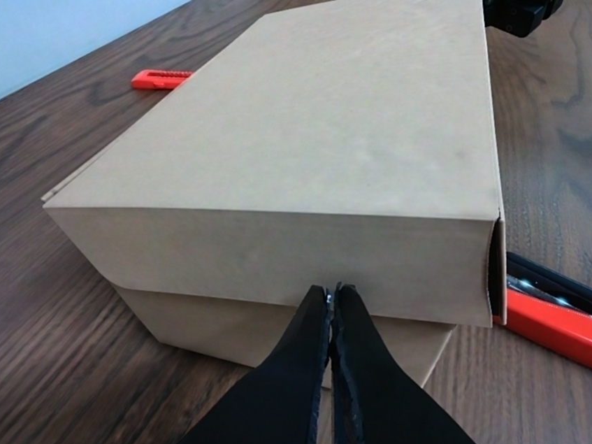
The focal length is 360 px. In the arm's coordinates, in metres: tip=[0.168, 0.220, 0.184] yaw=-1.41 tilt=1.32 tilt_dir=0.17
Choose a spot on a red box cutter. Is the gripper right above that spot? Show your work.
Red box cutter: at (163, 80)
Spot straight below the gripper: (323, 412)
Offset right in the picture ≈ -0.185 m
Offset up in the picture ≈ 0.304 m
Picture right, in the arm's axes = (cos(yaw), sin(yaw)) = (cos(-1.41), sin(-1.41)) = (0.160, -0.987)
Picture up, in the arm's axes = (-sin(yaw), cos(yaw)) = (0.987, 0.160)
Move = offset right * picture right + offset up * picture up = -0.185 * (0.160, -0.987) + 0.304 * (0.987, 0.160) = (0.270, 0.231) m
Goal = tip + move = (0.168, 0.220) + (0.270, 0.231) = (0.438, 0.451) m
Length of the move = sqrt(0.270^2 + 0.231^2) = 0.355 m
Lined up (within 0.02 m)? 0.355 >= 0.02, so no
